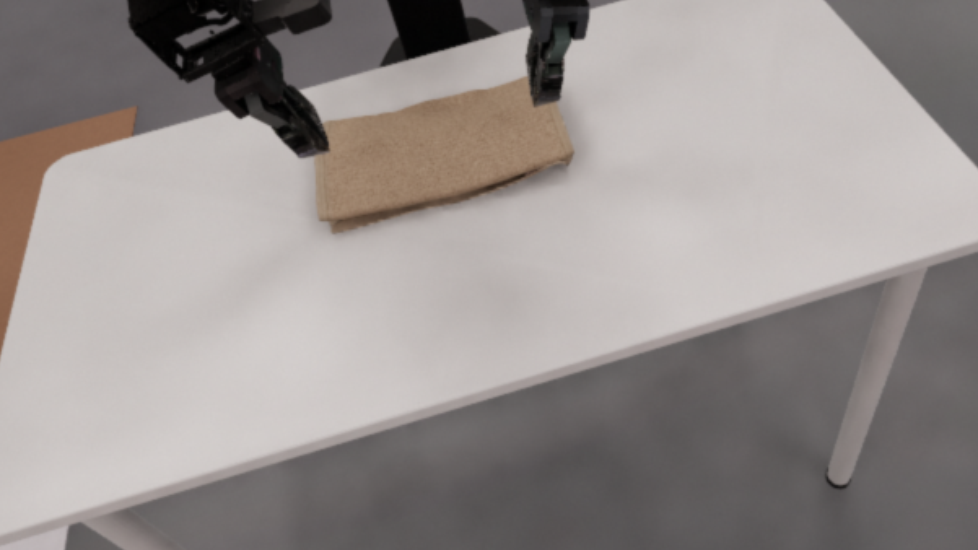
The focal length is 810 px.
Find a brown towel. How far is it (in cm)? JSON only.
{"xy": [436, 168], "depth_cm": 105.1}
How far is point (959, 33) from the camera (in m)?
2.25
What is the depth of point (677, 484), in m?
1.54
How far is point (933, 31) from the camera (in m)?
2.27
